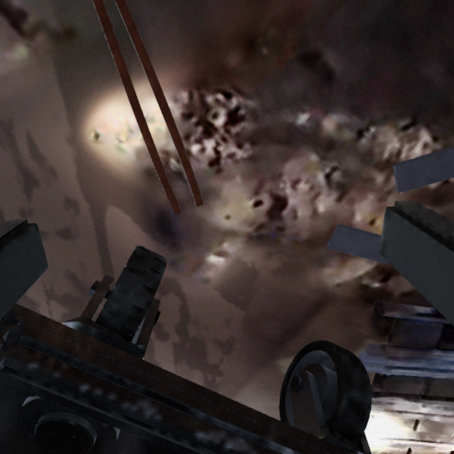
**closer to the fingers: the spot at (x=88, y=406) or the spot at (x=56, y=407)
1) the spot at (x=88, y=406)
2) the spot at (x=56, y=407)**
1) the spot at (x=88, y=406)

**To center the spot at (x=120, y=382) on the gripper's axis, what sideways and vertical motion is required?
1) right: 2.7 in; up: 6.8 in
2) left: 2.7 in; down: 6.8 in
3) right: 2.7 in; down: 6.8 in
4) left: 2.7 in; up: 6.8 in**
2) left: 2.7 in; down: 6.8 in

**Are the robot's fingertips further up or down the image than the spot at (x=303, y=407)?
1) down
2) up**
2) up

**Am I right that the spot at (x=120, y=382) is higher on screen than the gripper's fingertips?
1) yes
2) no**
2) no

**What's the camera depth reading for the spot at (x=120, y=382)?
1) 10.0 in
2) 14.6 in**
1) 10.0 in

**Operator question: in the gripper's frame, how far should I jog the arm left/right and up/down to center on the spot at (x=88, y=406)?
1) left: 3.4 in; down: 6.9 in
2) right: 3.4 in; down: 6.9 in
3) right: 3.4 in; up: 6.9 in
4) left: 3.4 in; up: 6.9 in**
1) left: 3.4 in; down: 6.9 in

